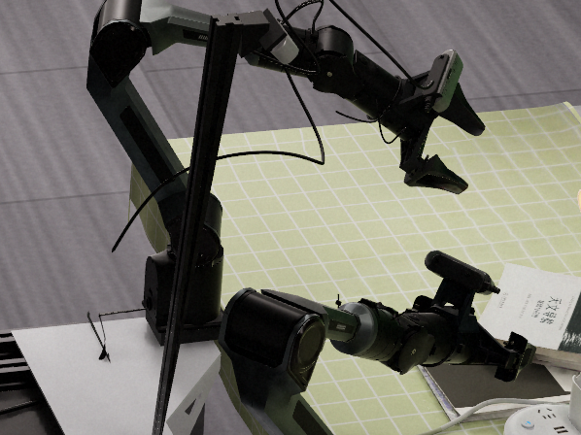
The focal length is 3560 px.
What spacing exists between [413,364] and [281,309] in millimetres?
286

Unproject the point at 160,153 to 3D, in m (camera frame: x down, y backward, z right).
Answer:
(-0.078, -4.359, -0.158)

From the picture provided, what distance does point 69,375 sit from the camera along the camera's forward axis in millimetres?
4387

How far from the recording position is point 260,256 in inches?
182.64

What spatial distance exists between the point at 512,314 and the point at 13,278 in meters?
1.770

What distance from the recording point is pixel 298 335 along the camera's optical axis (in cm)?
365.9

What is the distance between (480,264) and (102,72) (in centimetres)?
64.6

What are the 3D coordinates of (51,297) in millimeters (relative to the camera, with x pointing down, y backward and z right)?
(135, -6013, -402)

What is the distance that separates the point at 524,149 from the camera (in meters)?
4.946

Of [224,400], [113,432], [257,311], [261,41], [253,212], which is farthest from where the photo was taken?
[224,400]

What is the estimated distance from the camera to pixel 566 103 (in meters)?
5.062

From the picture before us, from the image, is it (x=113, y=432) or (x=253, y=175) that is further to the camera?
(x=253, y=175)

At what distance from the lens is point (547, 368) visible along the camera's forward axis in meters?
4.411

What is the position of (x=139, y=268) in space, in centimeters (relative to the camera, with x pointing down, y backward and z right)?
(8.7, -611.5, -25.9)

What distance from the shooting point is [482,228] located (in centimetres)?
473.7

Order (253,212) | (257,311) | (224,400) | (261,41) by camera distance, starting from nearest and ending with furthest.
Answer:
(257,311) → (261,41) → (253,212) → (224,400)

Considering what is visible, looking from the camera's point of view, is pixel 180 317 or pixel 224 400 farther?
pixel 224 400

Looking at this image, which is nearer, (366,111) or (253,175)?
(366,111)

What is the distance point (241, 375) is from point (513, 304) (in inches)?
33.23

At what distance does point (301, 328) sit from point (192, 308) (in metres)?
0.794

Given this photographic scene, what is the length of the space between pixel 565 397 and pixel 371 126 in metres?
0.753

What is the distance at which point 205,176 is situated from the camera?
4072 mm

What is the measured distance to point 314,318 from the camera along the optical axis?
3.674 meters
